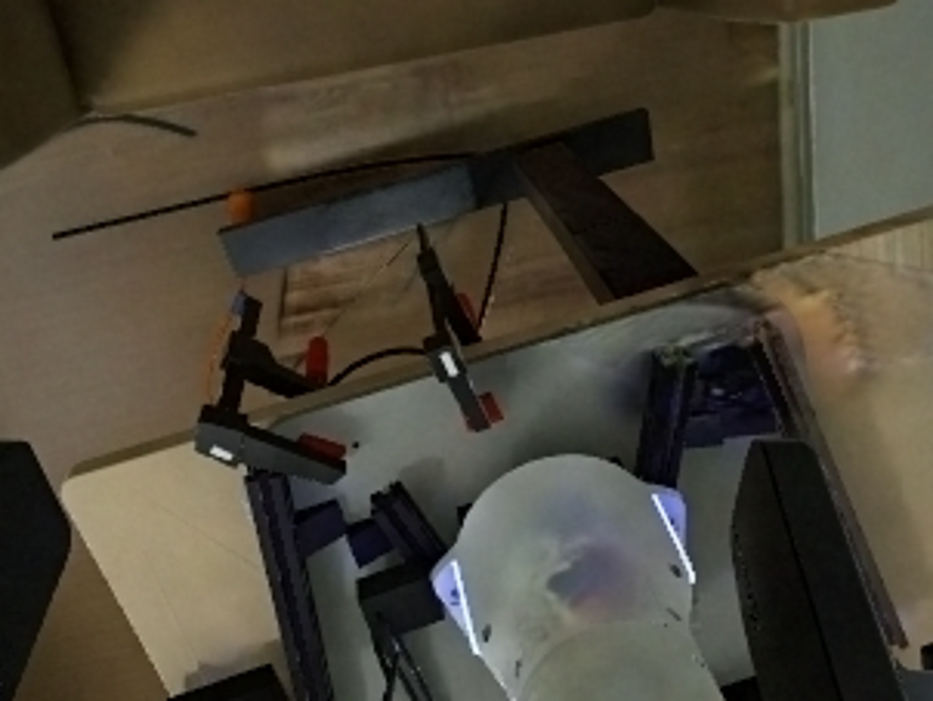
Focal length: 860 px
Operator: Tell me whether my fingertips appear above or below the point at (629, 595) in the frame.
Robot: Above
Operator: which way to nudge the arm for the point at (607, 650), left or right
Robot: Right
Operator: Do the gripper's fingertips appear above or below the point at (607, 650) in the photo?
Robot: Above
